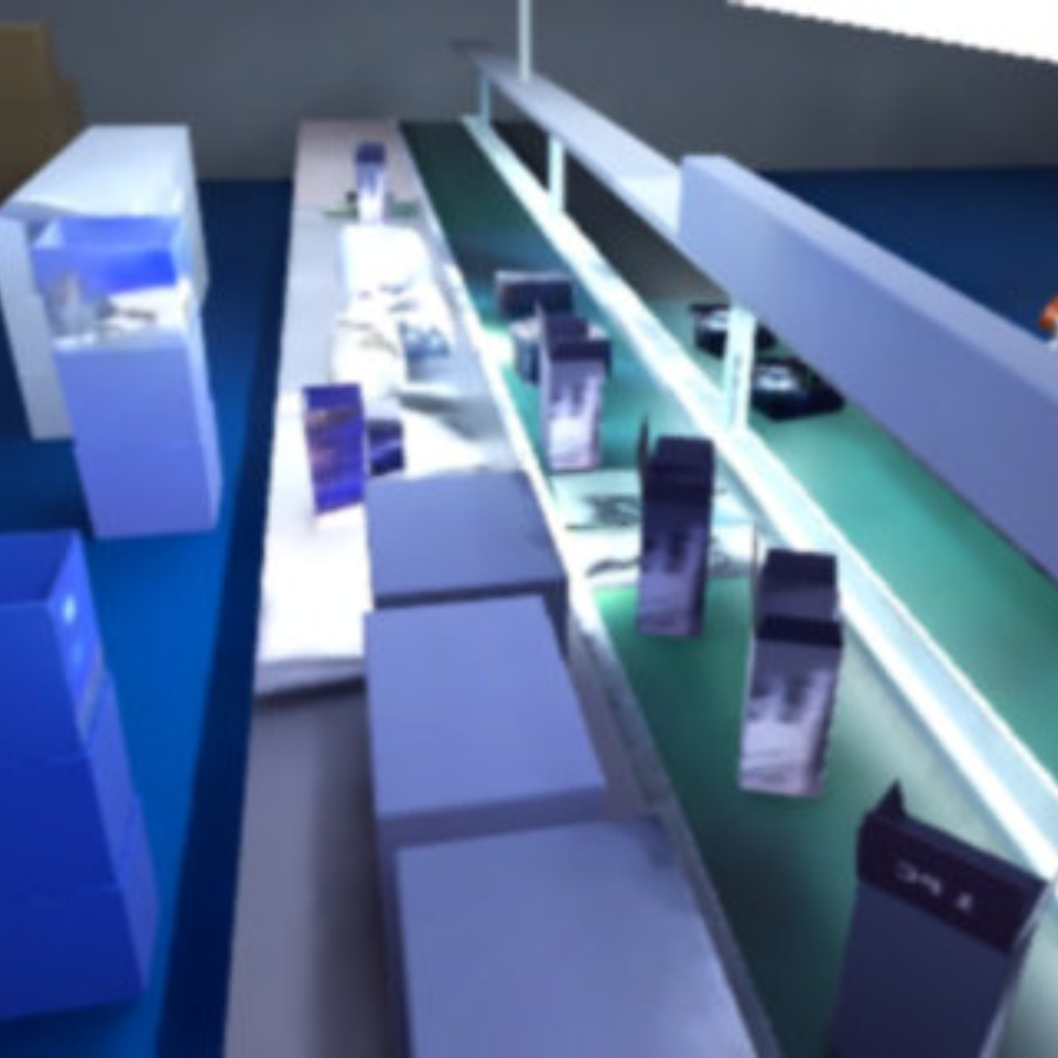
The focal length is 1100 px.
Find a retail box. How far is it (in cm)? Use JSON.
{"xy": [937, 910], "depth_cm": 108.0}
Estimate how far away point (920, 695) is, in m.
1.80
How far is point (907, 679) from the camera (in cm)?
183.8
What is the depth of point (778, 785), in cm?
162.4
